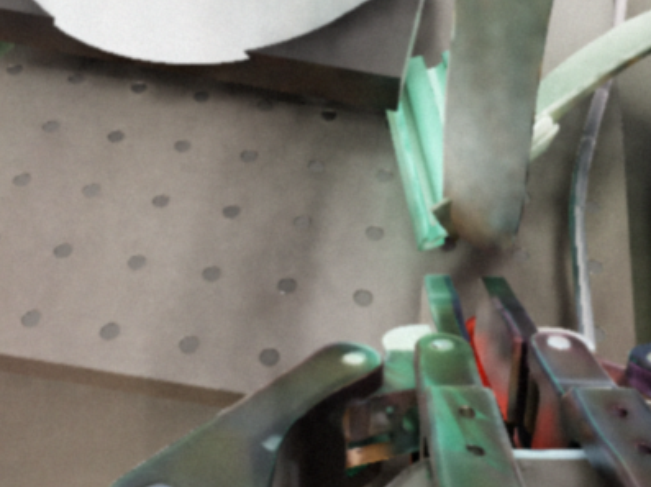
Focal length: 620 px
The image puts pixel (400, 332) at a depth of 14.2cm.
The distance between the lens and pixel (172, 438) is 19.6cm.
The vector from pixel (227, 335) to pixel (172, 438) has a length of 3.6cm.
The camera sees pixel (227, 335) at a depth of 20.0cm.
Of pixel (468, 110) and pixel (53, 53), the more distant from the viewpoint is pixel (53, 53).
The distance from the camera to pixel (181, 171) comes out to 23.4cm.
From the lens, pixel (15, 384) is about 20.7cm away.
Taking depth into account, pixel (15, 384) and pixel (468, 110) are 16.6cm apart.
